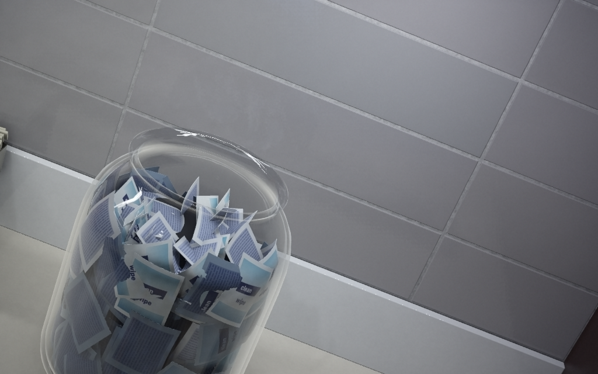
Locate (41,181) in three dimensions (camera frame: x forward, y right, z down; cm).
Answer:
(116.5, -30.8, -0.7)

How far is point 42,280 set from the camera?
1132 mm

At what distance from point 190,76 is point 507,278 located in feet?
1.447

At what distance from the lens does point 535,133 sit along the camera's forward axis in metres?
1.081

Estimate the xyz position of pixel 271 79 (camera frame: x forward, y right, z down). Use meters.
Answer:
(1.091, -0.030, -0.120)

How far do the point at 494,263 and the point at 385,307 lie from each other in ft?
0.460

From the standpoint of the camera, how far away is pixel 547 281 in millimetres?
1155

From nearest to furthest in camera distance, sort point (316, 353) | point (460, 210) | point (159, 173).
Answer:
point (159, 173) < point (460, 210) < point (316, 353)

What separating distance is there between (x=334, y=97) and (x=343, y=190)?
11.4cm

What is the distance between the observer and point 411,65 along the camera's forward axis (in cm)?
106.6

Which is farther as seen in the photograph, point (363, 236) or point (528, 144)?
point (363, 236)

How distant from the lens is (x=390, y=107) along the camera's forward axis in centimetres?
108.8

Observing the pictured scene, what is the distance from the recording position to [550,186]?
3.625ft

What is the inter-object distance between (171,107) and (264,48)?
13.0cm

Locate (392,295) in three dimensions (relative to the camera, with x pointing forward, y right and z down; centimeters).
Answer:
(118.5, 11.3, 13.2)

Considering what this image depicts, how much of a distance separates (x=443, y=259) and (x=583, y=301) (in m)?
0.174

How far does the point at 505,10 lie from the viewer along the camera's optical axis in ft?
3.376

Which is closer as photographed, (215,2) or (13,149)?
(215,2)

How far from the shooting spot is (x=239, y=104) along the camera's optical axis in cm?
110.8

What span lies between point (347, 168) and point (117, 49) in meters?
0.294

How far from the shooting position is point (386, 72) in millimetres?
1072

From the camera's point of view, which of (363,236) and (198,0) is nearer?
(198,0)

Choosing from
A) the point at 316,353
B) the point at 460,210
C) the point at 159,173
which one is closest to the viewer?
the point at 159,173
